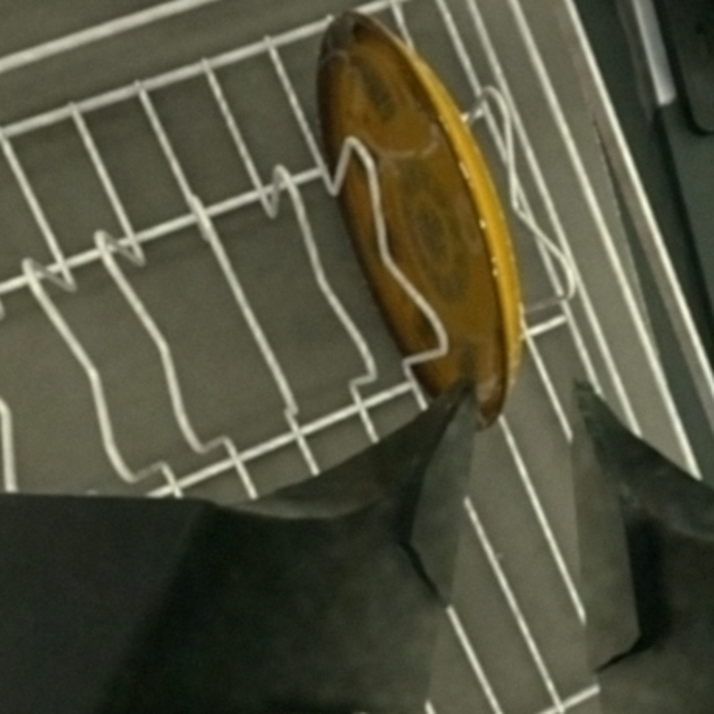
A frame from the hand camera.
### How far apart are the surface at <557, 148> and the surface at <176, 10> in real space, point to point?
0.174m

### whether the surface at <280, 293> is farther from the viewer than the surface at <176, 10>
yep

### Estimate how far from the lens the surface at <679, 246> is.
0.232m

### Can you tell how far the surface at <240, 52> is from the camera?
0.244m

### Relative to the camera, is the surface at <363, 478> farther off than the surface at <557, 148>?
nope

